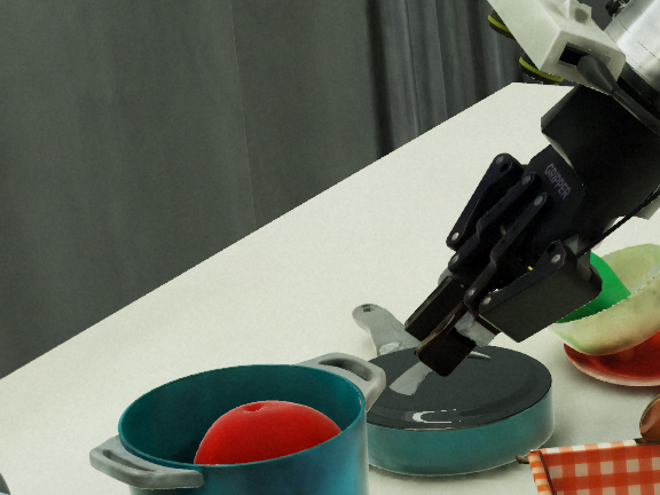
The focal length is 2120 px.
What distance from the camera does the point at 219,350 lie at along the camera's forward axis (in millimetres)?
1266

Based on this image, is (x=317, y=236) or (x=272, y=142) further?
(x=272, y=142)

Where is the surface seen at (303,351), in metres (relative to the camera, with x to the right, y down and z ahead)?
(-0.016, 0.061, 1.252)

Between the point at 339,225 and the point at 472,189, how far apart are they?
10.9 centimetres

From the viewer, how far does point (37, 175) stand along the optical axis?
6.917ft

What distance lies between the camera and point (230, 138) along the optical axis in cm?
239.0

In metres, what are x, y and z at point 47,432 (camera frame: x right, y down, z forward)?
(-0.156, 0.102, 1.173)

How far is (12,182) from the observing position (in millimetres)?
2092

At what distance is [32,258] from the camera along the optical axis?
2126 mm

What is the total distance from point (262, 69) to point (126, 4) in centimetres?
26.7

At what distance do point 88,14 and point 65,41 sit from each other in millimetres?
53

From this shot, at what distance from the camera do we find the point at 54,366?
1.26 metres

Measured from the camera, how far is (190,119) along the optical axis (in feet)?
7.68

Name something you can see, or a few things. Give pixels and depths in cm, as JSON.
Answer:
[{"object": "frying pan", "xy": [537, 419], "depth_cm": 108.3}, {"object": "pale bowl", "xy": [652, 290], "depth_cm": 115.3}]

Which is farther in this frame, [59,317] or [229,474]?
[59,317]

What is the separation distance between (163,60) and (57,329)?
0.33 metres

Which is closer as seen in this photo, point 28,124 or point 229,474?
point 229,474

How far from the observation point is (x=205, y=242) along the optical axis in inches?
94.06
